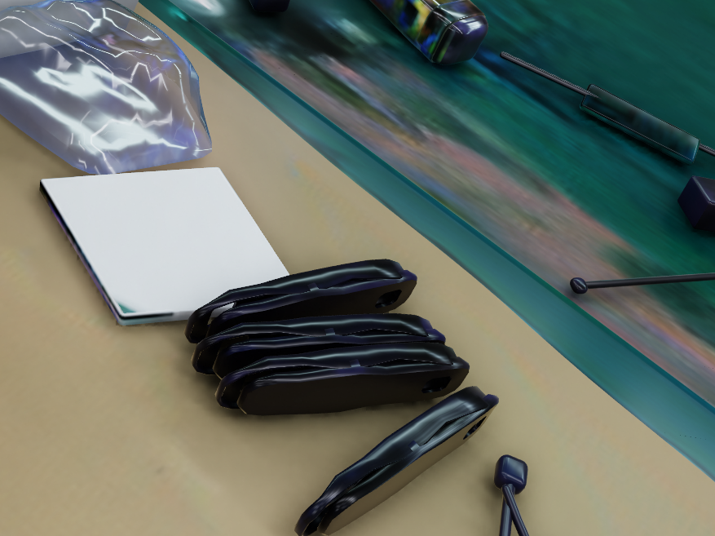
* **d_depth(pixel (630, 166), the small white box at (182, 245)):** 18.5cm
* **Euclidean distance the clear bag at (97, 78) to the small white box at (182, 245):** 8.1cm
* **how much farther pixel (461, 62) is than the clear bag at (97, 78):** 19.0cm
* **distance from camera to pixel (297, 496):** 44.2cm
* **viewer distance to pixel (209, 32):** 62.3cm
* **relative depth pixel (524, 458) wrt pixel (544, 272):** -10.2cm
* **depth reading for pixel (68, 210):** 49.1cm
